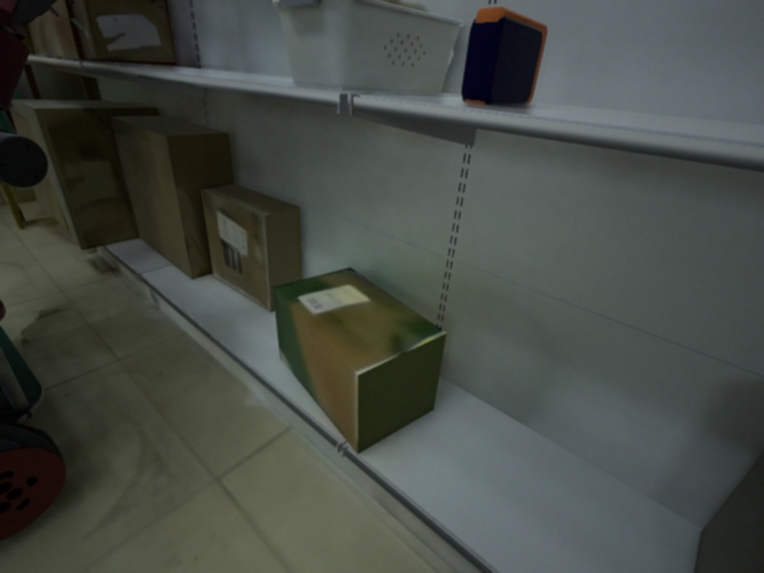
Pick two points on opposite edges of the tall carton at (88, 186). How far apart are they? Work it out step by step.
Real size ≈ 46.8 cm
Edges: (88, 248), (90, 102)
Apparent size = sqrt((90 - 88)^2 + (248 - 102)^2) = 146 px
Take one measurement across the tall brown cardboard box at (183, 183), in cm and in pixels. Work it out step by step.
Real size ≈ 52.6 cm
Edges: (167, 116), (206, 275)
Apparent size = sqrt((206 - 167)^2 + (275 - 116)^2) = 164 px
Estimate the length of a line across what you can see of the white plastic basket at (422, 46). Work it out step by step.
Real size ≈ 24.4 cm
Edges: (285, 42), (453, 48)
Apparent size = sqrt((453 - 285)^2 + (48 - 42)^2) = 168 px
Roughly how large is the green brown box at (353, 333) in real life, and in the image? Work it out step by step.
Real size ≈ 36.7 cm
Edges: (308, 277), (420, 416)
Apparent size = sqrt((420 - 308)^2 + (416 - 277)^2) = 179 px
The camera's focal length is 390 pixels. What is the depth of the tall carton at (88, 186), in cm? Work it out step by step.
Depth = focal length * real size / apparent size = 390 * 46.8 / 146 = 125.0 cm
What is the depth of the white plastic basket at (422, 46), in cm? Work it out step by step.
Depth = focal length * real size / apparent size = 390 * 24.4 / 168 = 56.6 cm
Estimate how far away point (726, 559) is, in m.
0.471
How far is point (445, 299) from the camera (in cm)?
80.2
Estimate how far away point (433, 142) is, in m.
0.704
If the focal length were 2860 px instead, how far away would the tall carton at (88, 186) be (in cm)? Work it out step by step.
Depth = focal length * real size / apparent size = 2860 * 46.8 / 146 = 916.8 cm
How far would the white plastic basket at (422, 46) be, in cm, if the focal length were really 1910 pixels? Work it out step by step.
Depth = focal length * real size / apparent size = 1910 * 24.4 / 168 = 277.4 cm
